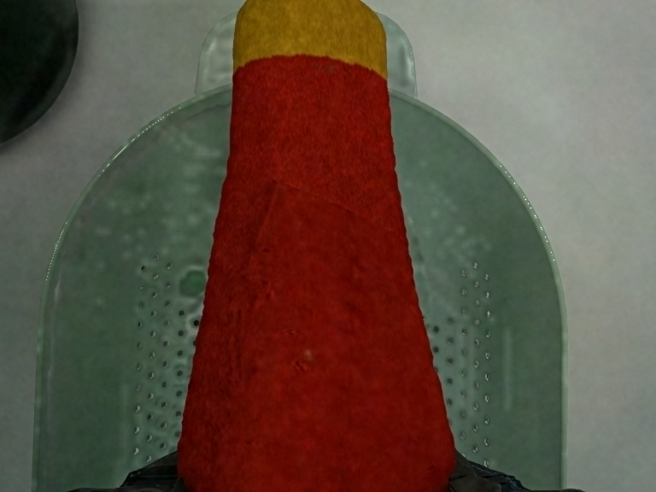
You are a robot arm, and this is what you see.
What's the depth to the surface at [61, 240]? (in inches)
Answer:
9.3 inches
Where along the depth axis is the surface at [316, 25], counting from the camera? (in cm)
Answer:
17.0 centimeters
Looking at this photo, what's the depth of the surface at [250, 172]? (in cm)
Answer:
16.4 centimeters
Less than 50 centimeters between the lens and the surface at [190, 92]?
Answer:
yes
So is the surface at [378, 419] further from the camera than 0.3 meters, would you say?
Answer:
no
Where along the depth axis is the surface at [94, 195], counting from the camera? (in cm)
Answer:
24.2 centimeters
